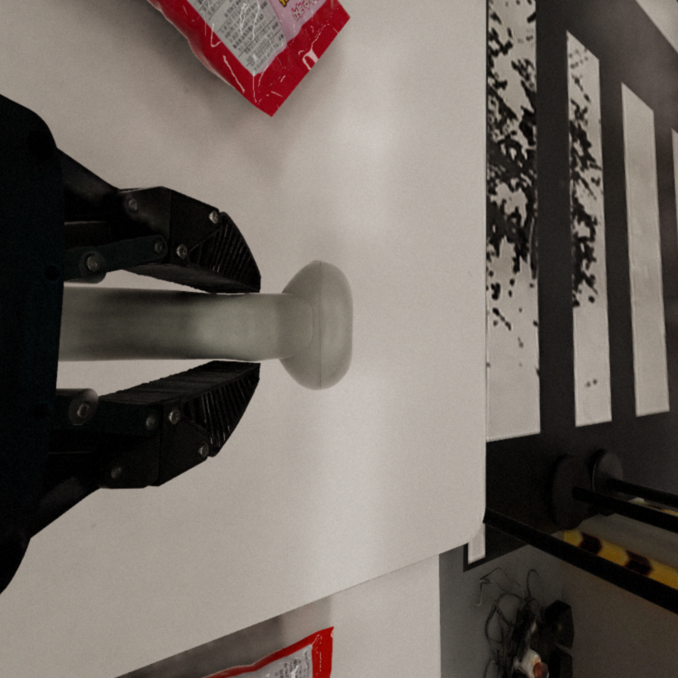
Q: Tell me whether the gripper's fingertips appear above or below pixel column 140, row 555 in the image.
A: above
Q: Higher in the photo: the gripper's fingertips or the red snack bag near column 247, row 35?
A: the red snack bag near column 247, row 35
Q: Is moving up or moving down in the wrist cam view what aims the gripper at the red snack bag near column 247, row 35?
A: up
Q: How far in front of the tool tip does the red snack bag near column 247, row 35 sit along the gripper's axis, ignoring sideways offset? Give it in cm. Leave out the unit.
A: 8.2
